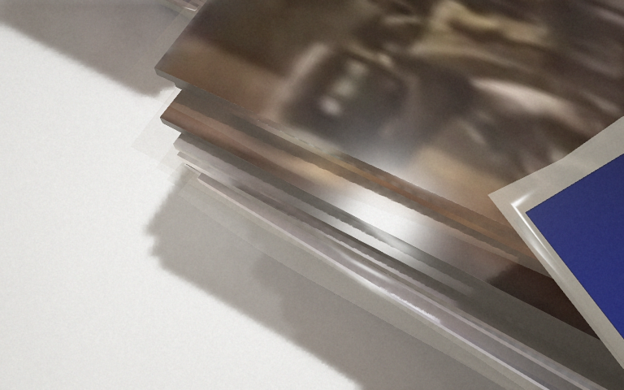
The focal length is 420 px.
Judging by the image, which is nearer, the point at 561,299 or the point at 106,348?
the point at 561,299

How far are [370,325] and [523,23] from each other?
116mm

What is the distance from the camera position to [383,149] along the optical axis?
0.11 meters

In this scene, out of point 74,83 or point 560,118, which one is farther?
point 74,83

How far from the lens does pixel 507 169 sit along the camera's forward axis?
11.0 cm

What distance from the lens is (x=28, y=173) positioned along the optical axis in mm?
176

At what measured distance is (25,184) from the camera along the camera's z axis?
17.4 centimetres

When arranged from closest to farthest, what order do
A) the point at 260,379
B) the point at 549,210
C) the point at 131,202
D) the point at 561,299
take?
the point at 549,210 → the point at 561,299 → the point at 260,379 → the point at 131,202

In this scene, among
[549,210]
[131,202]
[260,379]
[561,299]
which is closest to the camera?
[549,210]

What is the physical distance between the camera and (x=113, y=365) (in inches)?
5.95

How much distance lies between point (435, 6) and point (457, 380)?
131mm

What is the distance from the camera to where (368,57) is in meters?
0.12

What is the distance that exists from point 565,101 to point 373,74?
0.180 ft

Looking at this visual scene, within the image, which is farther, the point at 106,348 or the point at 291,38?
the point at 106,348

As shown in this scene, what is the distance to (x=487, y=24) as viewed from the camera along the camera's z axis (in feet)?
0.42

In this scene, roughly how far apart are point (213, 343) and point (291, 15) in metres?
0.12

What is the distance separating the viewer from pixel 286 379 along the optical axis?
0.504ft

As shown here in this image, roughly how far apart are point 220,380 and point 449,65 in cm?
13.0

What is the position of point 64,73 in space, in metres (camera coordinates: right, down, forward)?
(-0.115, -0.056, 0.196)

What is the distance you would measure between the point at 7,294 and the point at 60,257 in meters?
0.02

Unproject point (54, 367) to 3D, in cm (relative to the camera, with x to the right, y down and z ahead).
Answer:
(-9.1, 6.1, 14.9)

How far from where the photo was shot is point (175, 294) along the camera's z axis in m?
0.16

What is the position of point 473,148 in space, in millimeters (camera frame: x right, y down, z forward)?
(42, -12, 111)
